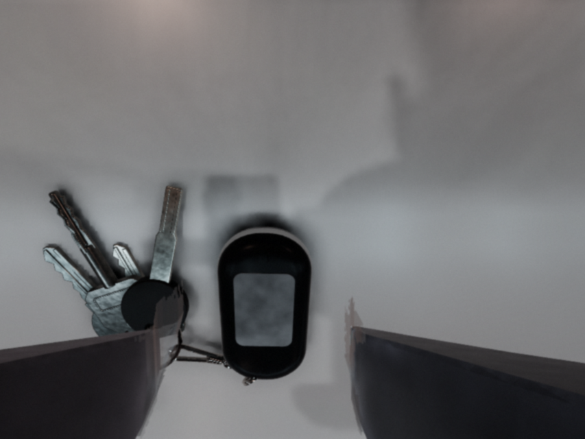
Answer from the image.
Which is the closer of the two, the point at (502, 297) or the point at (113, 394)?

From the camera's viewpoint, the closer of the point at (502, 297) and the point at (113, 394) is the point at (113, 394).

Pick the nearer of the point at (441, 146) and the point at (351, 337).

Depth-wise, of the point at (441, 146) and the point at (351, 337), the nearer is the point at (351, 337).

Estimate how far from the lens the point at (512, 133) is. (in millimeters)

In camera coordinates, the point at (512, 133) has a depth of 124 mm.

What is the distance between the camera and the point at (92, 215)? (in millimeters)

Relative to the camera, the point at (92, 215) sits at a depth of 131 mm.

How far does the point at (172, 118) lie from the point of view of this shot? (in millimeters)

The point at (172, 118) is at a depth of 117 mm.

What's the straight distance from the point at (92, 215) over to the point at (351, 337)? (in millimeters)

The 3D distance between the point at (92, 215) and the point at (351, 337) comes to 105 mm.

